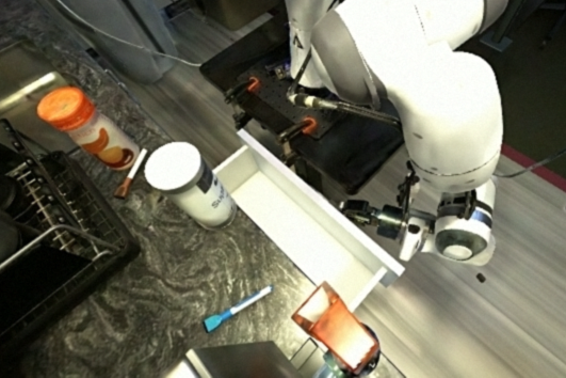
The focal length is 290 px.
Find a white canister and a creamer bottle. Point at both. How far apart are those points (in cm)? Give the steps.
White canister: pixel (198, 199), depth ~ 44.1 cm
Creamer bottle: pixel (103, 144), depth ~ 54.9 cm
Gap across the image ~ 24.4 cm
Depth gap = 54.9 - 44.1 = 10.8 cm
Straight-line distance = sqrt(gap across the image**2 + depth gap**2) = sqrt(24.4**2 + 10.8**2) = 26.7 cm
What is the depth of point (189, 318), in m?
0.484
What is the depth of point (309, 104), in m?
0.339
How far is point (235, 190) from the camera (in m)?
0.798
